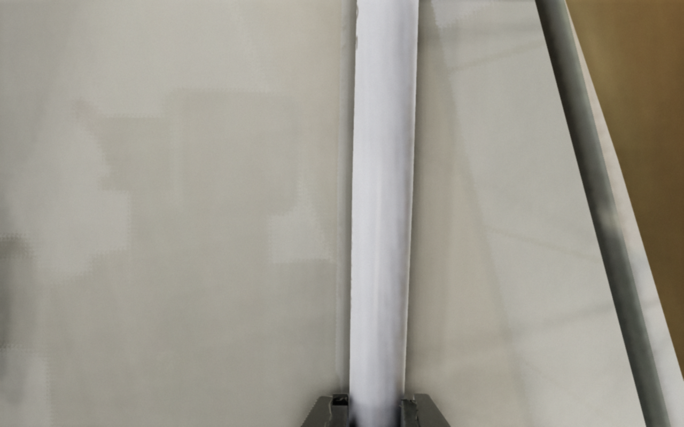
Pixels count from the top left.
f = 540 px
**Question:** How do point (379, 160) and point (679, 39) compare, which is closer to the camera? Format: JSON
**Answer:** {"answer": "point (679, 39)"}

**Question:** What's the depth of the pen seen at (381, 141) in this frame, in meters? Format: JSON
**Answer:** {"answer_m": 0.084}

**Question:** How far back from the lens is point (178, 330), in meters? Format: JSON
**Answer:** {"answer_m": 0.090}

